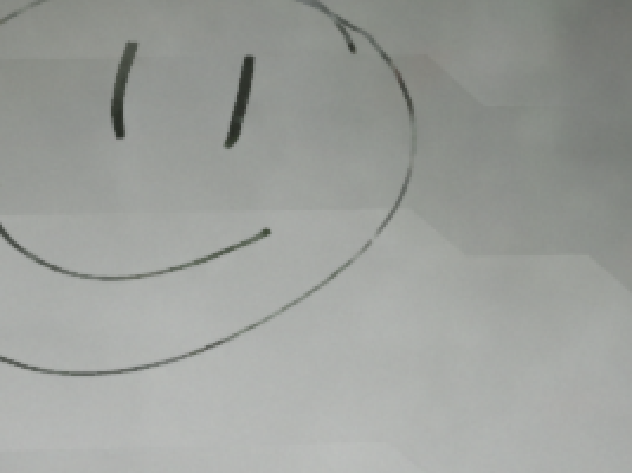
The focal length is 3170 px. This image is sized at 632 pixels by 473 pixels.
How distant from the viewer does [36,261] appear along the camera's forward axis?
1.248m

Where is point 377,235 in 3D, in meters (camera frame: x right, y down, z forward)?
(0.024, 0.000, 1.259)

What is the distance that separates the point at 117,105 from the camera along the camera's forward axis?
3.953 ft

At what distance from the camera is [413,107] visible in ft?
4.006

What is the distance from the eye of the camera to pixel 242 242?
1253 millimetres

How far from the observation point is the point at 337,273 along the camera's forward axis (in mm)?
1269

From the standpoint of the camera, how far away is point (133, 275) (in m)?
1.258

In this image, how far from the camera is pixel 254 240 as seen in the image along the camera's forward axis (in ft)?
4.112

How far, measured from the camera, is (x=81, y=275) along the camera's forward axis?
1.255 meters

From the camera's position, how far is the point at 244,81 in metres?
1.205
